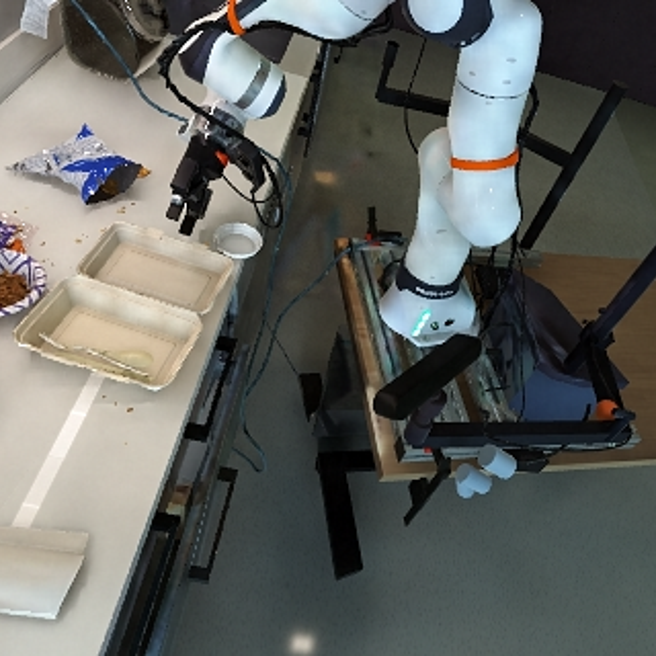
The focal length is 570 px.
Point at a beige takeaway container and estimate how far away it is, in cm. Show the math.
Location: (126, 308)
Opposite edges: (74, 275), (196, 338)
Size in the image = √((196 − 74)² + (338 − 275)²) = 137 px
Physical size ≈ 22.5 cm
Depth = focal length × physical size ÷ size in the image = 570 × 22.5 ÷ 137 = 93.6 cm
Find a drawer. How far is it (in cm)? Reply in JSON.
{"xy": [169, 609], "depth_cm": 89.2}
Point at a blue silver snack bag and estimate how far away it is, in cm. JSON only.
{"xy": [89, 167], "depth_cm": 109.3}
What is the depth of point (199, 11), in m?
2.06
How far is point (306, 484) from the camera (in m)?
1.76
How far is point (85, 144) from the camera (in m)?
1.13
